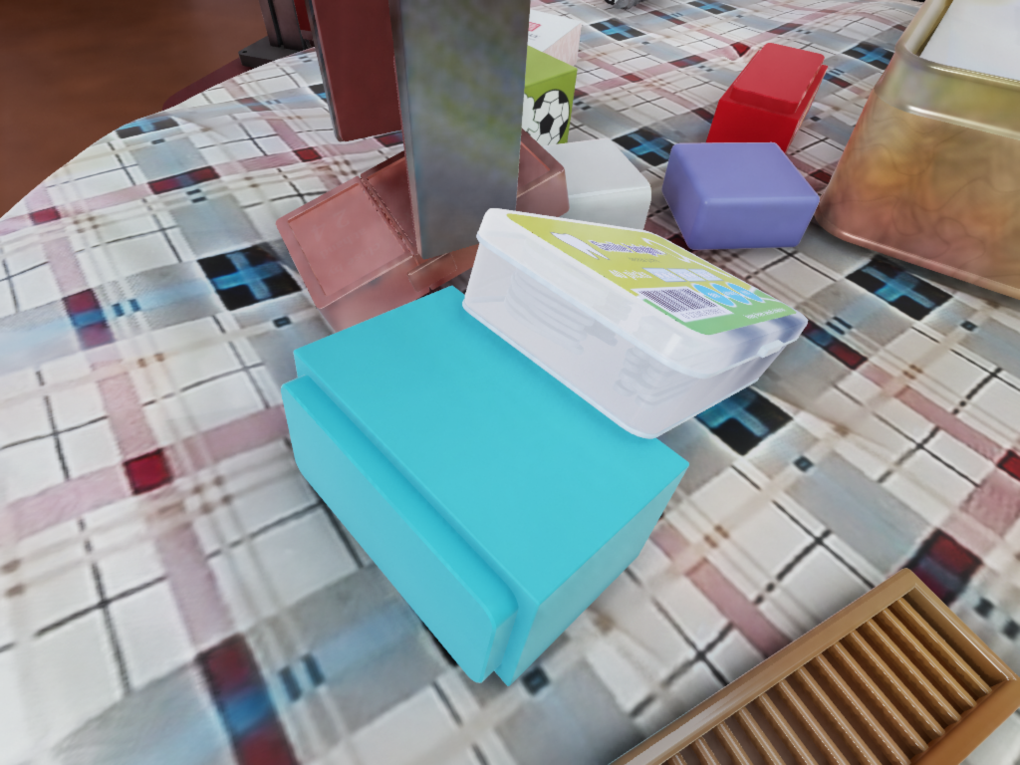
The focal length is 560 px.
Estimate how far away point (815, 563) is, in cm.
12.0
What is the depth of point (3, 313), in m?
0.15
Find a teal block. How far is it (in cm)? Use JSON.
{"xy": [541, 506], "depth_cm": 8.6}
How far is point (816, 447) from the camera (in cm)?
14.1
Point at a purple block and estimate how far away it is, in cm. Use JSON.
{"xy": [761, 191], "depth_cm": 18.2}
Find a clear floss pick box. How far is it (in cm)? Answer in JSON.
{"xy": [668, 348], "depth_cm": 8.8}
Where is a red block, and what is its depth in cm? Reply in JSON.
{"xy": [794, 76], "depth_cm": 23.4}
